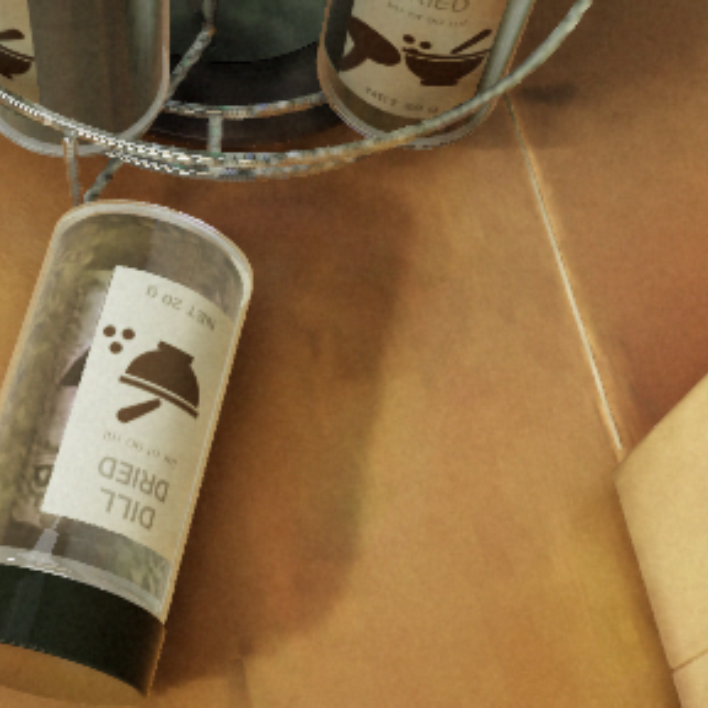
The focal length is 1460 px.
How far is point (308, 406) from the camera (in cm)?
32.1
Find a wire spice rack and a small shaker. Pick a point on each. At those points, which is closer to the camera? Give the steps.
Wire spice rack: pixel (244, 45), depth ≈ 34.7 cm
Small shaker: pixel (84, 478), depth ≈ 26.3 cm
Compare the depths: 26.3 < 34.7
Closer: small shaker
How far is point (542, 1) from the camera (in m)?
0.37
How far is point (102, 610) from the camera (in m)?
0.26
